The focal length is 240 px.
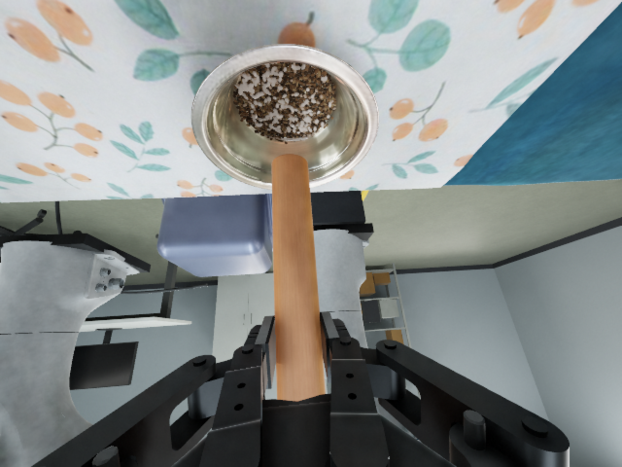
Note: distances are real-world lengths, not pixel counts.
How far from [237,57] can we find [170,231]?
1.380ft

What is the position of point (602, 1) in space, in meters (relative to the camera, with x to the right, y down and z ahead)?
(0.185, -0.147, 0.153)

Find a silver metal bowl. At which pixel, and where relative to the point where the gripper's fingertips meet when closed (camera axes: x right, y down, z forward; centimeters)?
(219, 113), offset (-5.9, -14.7, 3.1)

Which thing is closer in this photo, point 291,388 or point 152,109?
point 291,388

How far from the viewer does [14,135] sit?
0.215 m

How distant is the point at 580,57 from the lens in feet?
0.619

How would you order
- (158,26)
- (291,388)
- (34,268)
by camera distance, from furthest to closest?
(34,268)
(158,26)
(291,388)

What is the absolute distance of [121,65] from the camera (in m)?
0.168

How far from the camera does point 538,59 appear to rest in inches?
7.30

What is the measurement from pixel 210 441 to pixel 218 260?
1.556 ft

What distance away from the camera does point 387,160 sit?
28.3cm

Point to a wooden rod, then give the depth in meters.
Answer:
(292, 372), 0.127 meters

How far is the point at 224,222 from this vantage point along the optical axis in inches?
18.86

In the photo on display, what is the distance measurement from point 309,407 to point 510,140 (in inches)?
13.28

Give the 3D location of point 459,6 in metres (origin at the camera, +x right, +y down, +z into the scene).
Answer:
(0.092, -0.141, 0.151)

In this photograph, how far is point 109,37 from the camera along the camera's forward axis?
0.152 m

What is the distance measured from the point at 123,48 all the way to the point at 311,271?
18.9 cm

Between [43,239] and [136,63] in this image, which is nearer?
[136,63]

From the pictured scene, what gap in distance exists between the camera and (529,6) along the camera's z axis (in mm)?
154
